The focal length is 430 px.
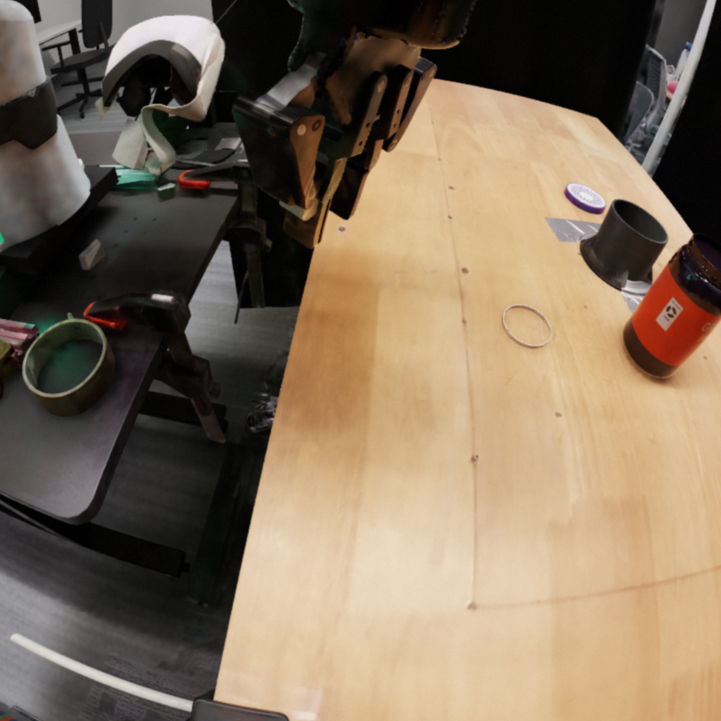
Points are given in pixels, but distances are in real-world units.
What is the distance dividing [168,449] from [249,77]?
40.45 inches

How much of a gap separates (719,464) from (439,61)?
94.9 cm

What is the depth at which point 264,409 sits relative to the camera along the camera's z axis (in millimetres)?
1172

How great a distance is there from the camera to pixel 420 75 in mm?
186

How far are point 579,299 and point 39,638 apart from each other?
4.516ft

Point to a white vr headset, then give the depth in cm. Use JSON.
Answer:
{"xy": [145, 44], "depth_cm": 42.8}

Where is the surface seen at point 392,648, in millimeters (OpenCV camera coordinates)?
(23, 168, 212)

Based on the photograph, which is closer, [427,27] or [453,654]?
[427,27]

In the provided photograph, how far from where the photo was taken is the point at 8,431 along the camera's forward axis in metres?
0.269

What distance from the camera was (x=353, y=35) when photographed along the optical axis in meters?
0.118

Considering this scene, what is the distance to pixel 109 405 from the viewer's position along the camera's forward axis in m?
0.300

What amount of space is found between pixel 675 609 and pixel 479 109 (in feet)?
2.692

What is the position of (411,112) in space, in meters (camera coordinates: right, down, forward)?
(0.031, -0.137, 0.211)

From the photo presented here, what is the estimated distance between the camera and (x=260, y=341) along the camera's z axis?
1403 mm

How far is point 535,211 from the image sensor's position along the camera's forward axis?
0.496 meters

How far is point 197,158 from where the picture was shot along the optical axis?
0.528m

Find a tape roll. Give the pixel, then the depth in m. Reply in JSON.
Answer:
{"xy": [47, 342], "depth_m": 0.310}

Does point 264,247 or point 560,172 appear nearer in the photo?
point 264,247

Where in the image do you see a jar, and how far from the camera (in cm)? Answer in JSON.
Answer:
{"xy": [685, 311], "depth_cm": 28.8}

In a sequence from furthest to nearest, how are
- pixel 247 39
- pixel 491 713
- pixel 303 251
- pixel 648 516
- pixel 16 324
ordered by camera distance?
pixel 303 251 → pixel 247 39 → pixel 16 324 → pixel 648 516 → pixel 491 713
